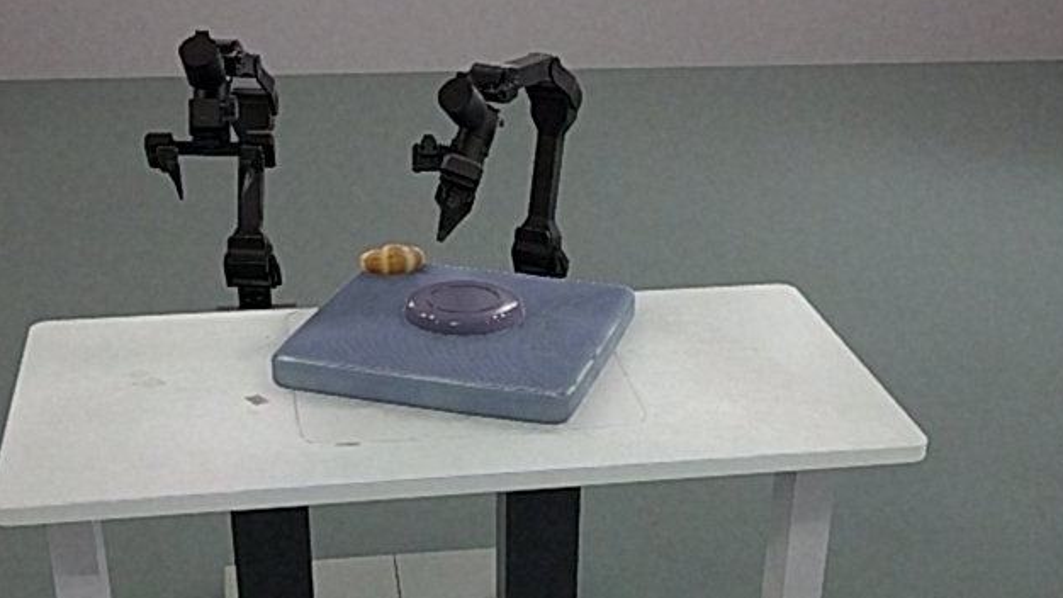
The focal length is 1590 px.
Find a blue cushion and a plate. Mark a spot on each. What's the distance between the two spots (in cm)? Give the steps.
Blue cushion: pixel (367, 330), depth ≈ 228.2 cm
Plate: pixel (462, 301), depth ≈ 232.6 cm
Gap across the image ≈ 14.3 cm
Depth gap = 232.6 - 228.2 = 4.4 cm
Total distance = √(gap across the image² + depth gap²) = √(14.3² + 4.4²) = 15.0 cm
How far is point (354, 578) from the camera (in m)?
3.24
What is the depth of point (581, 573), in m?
3.36
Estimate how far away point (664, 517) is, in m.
3.57
